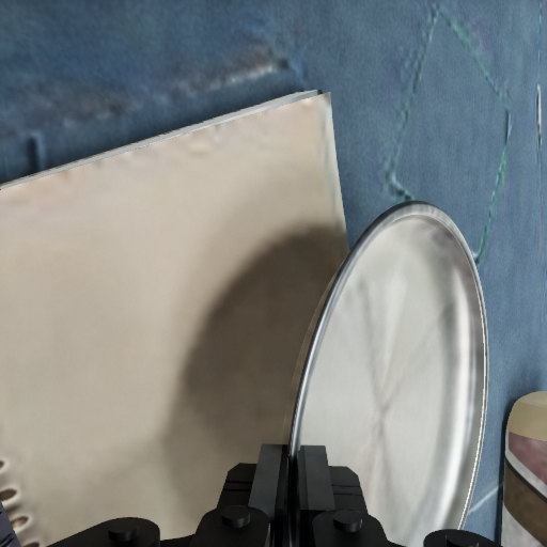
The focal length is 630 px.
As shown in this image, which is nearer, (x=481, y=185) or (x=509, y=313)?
(x=481, y=185)

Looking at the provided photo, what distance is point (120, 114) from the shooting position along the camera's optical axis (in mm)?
172

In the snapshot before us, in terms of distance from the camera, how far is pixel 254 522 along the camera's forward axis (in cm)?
10.8

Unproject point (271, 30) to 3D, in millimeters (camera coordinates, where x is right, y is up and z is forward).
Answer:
(-1, 82, 213)

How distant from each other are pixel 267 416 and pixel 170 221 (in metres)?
0.076

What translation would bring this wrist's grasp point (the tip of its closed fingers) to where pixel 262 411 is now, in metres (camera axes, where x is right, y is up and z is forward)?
(-0.008, 0.006, 0.060)

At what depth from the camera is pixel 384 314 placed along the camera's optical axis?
20.5cm

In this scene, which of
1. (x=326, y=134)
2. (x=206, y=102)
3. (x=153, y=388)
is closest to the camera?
(x=153, y=388)

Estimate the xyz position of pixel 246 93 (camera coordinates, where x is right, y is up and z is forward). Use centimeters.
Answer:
(-0.9, 5.9, 20.6)

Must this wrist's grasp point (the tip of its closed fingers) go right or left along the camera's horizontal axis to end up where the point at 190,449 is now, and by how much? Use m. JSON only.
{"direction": "left", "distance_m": 0.029}

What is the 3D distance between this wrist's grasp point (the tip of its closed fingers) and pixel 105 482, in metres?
0.052

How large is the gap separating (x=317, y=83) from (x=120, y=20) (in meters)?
0.085

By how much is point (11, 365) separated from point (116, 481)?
0.045 metres

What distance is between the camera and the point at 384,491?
0.695 feet

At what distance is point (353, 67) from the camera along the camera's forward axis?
0.248 metres

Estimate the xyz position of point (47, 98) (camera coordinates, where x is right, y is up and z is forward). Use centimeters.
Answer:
(-5.6, 4.3, 15.7)

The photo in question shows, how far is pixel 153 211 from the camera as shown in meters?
0.169

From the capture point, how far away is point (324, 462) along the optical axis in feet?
0.455

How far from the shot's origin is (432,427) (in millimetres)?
241

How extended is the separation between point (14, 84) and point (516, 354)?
0.339 m

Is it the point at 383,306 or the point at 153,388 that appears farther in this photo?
the point at 383,306

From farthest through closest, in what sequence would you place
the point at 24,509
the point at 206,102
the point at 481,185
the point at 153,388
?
1. the point at 481,185
2. the point at 206,102
3. the point at 153,388
4. the point at 24,509

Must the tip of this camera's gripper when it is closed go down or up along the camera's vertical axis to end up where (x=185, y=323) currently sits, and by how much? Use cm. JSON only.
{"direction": "up", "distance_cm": 3.8}

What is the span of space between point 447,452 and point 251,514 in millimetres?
157

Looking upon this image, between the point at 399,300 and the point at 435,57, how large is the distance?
0.140 m

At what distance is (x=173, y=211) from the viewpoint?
0.569ft
